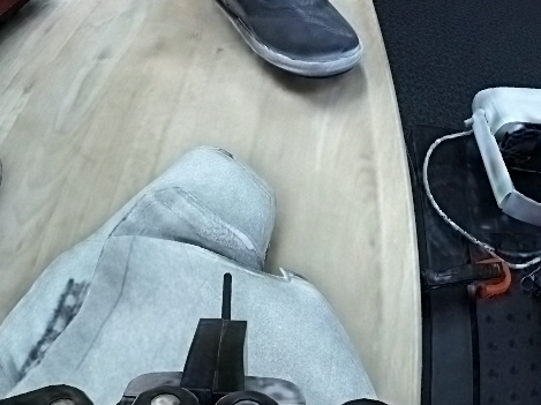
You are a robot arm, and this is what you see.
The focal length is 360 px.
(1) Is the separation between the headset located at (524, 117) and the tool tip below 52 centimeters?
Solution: yes
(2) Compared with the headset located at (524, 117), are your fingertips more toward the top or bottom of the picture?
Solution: bottom
